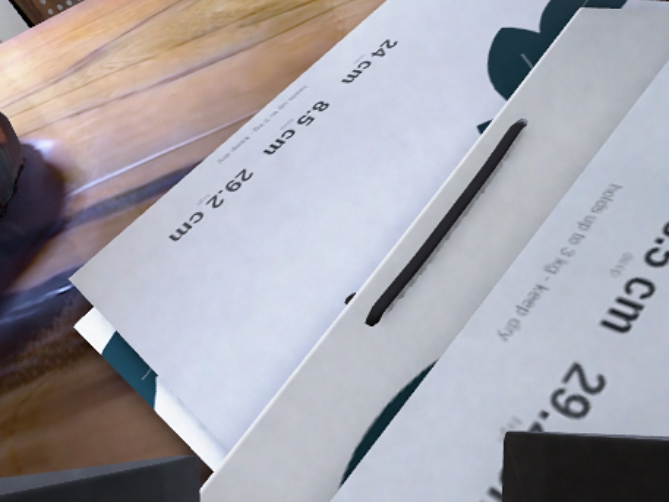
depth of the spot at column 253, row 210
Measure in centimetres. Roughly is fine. 27 cm from the camera.
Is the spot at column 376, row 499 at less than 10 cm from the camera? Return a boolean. False
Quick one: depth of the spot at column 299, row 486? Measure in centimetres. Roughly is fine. Around 17 cm.
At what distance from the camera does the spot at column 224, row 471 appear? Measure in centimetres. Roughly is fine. It's about 18 cm away.
